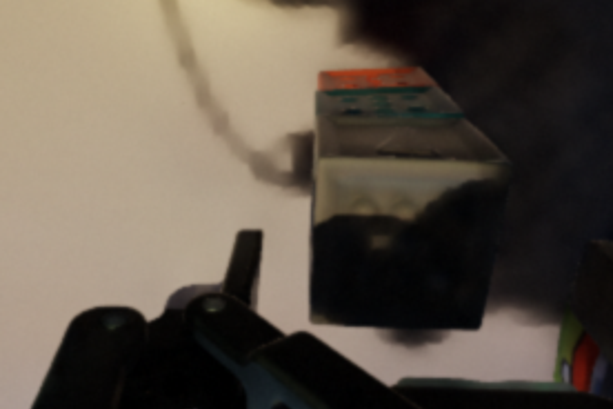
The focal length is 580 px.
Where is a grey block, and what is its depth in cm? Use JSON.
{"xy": [403, 261], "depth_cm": 17.3}
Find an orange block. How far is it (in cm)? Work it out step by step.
Pixel: (409, 78)
Edge pixels: (317, 79), (428, 76)
Size in the image = √((428 - 317)² + (79 - 76)²) = 111 px
Physical size ≈ 5.3 cm
Distance from the camera = focal length × physical size / size in the image = 580 × 5.3 / 111 = 27.7 cm
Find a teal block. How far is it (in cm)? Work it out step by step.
Pixel: (327, 105)
Edge pixels: (315, 102), (454, 102)
Size in the image = 454 - 315 = 139 px
Physical size ≈ 5.3 cm
Distance from the camera = focal length × physical size / size in the image = 580 × 5.3 / 139 = 22.1 cm
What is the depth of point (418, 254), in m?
0.17
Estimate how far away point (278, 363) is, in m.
0.09
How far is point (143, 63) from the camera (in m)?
0.31
